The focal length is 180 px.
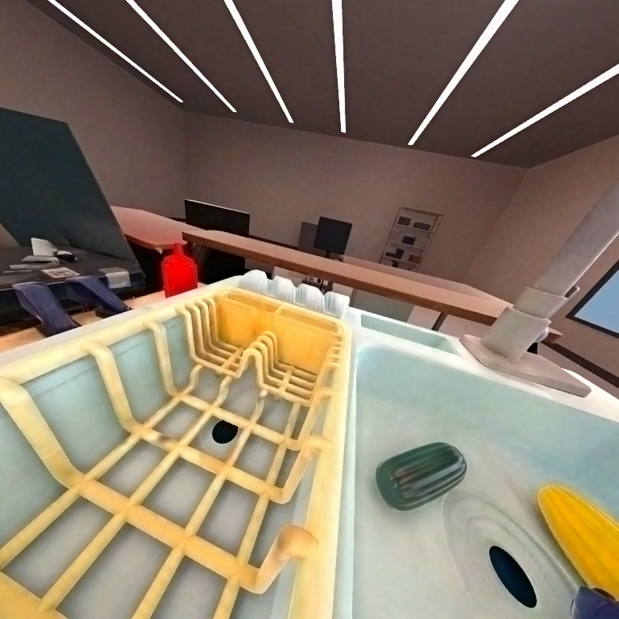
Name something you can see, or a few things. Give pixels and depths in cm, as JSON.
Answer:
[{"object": "dark green cucumber", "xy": [418, 486], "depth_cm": 9.9}, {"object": "yellow dish rack", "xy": [267, 329], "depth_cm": 15.1}, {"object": "blue clamp", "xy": [35, 294], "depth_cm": 17.9}, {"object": "grey faucet spout", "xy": [545, 301], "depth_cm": 14.3}]

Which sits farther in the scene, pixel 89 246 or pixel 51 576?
pixel 89 246

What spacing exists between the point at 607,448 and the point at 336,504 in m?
0.23

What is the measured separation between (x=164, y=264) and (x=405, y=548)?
295 mm

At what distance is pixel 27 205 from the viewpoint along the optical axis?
0.47 m

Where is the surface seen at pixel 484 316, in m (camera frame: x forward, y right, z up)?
(0.269, 0.261, -0.010)

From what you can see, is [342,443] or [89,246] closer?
[342,443]

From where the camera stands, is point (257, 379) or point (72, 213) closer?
point (257, 379)

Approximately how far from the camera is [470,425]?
0.508 ft

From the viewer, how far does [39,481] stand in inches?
3.02

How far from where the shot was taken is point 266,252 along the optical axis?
334 millimetres

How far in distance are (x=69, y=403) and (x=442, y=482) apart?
194 mm

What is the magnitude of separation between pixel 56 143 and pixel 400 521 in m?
0.77

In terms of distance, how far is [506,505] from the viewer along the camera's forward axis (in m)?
0.12

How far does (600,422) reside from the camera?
13.0 centimetres

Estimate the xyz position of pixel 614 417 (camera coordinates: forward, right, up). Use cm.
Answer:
(13.1, 22.2, -7.8)

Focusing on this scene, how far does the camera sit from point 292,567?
0.06m

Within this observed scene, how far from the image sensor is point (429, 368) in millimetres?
148
